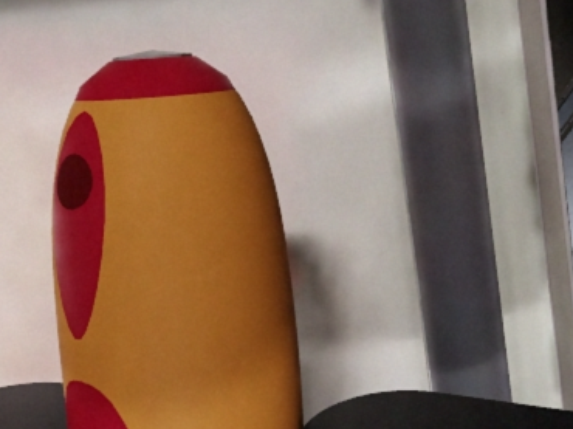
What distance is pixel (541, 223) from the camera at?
around 6.7 inches
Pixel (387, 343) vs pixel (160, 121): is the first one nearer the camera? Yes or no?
no
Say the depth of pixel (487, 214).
around 6.3 inches
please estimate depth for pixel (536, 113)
around 6.4 inches
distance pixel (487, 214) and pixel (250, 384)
around 3.1 inches
